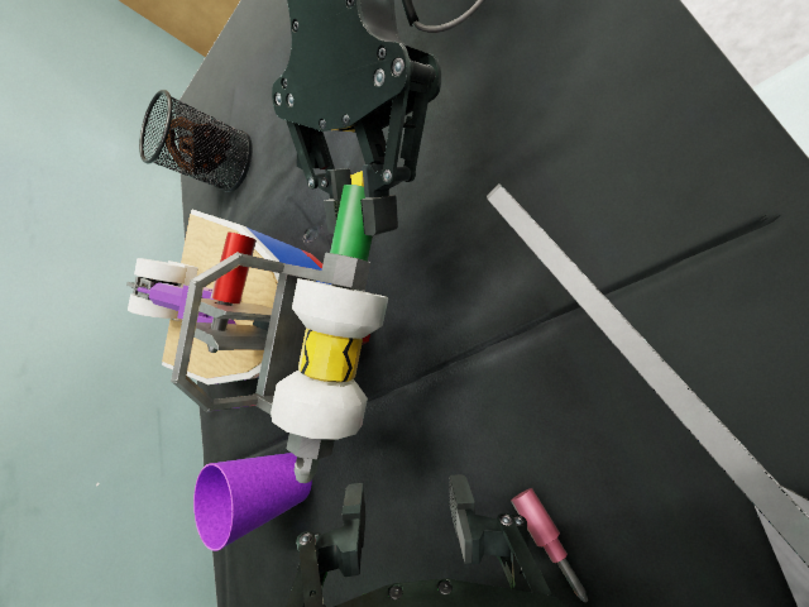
- How far apart are the fingertips and the white faceted wheel at x=344, y=412?
- approx. 0.051m
- How far apart are the fingertips and the yellow cylinder at x=339, y=357?
- approx. 0.075m
- How far apart are the fingertips and the purple cup at x=226, y=508?
- approx. 0.229m
